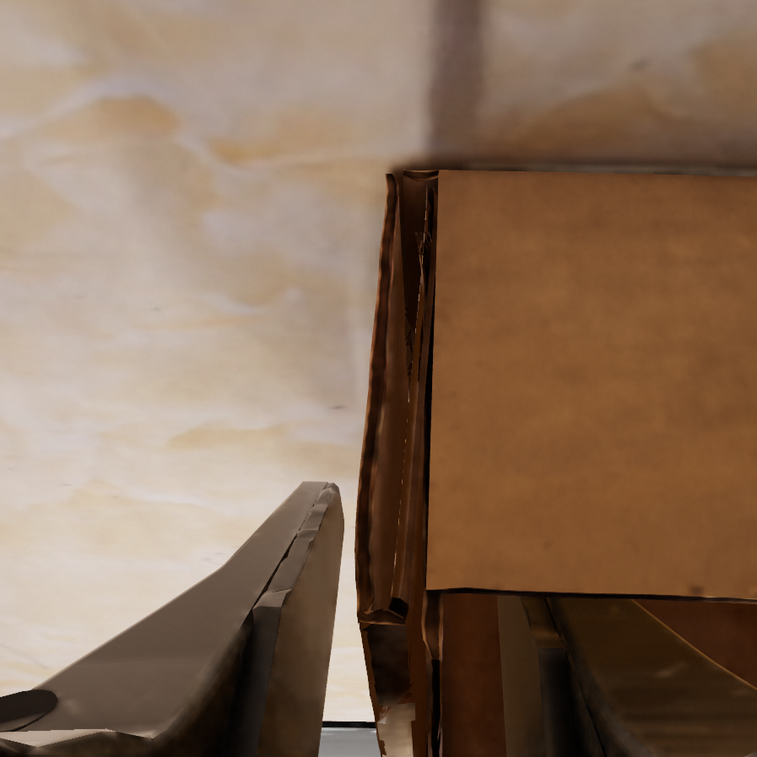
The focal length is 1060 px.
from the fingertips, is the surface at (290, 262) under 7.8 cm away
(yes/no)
Yes.

